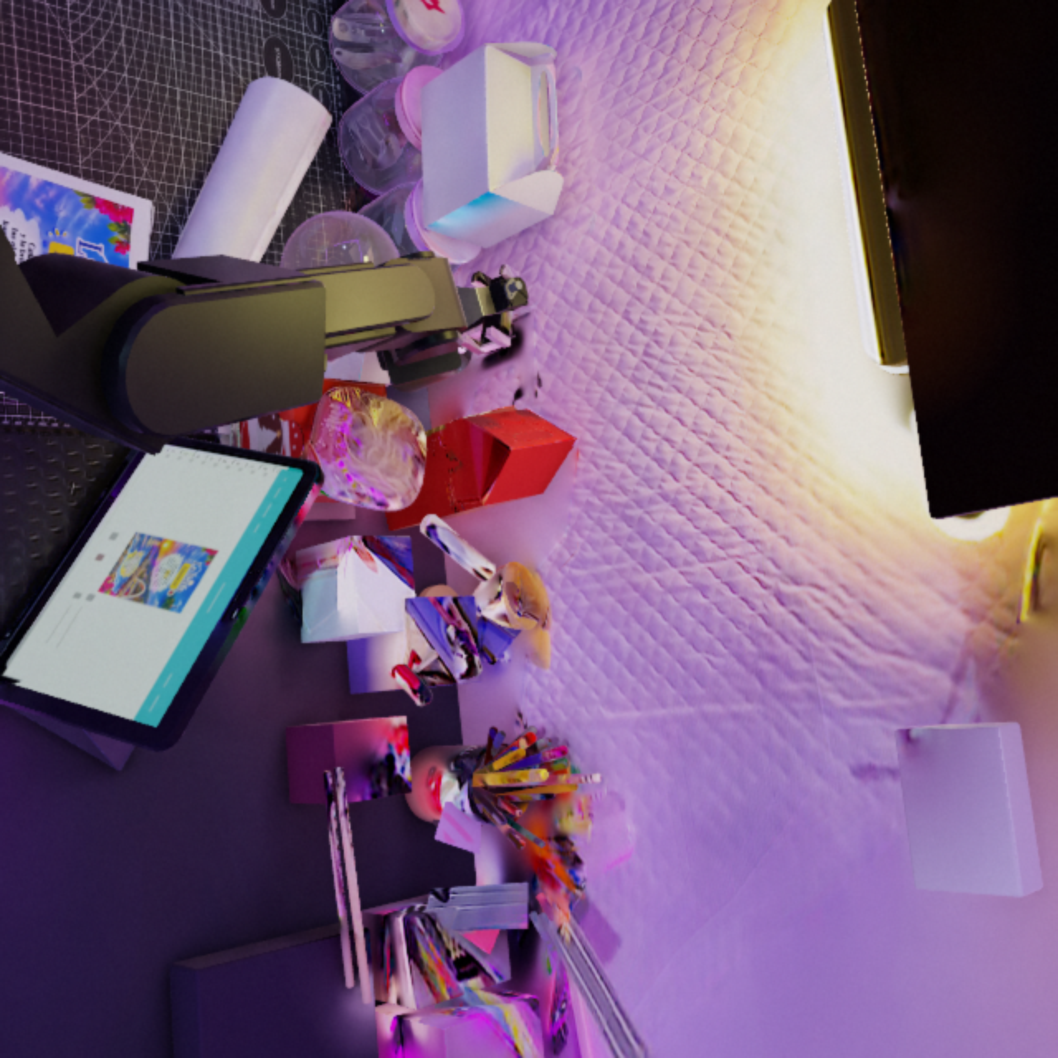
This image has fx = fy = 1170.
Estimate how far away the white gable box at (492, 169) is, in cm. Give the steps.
Actual span ≈ 18.8 cm
Opposite edges: (489, 43), (494, 244)
Apparent span = √((494 - 489)² + (244 - 43)²) = 201 px
Distance = focal length × actual span / apparent span = 1170 × 18.8 / 201 = 109.4 cm
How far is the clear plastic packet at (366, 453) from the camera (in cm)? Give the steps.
Actual span ≈ 10.6 cm
Opposite edges: (354, 505), (381, 397)
Apparent span = √((381 - 354)² + (505 - 397)²) = 111 px
Distance = focal length × actual span / apparent span = 1170 × 10.6 / 111 = 111.7 cm
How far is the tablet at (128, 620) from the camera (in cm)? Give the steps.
Actual span ≈ 27.6 cm
Opposite edges: (63, 738), (228, 444)
Apparent span = √((228 - 63)² + (738 - 444)²) = 337 px
Distance = focal length × actual span / apparent span = 1170 × 27.6 / 337 = 95.8 cm
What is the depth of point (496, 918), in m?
1.084
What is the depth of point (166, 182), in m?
1.095
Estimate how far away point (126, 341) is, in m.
0.623
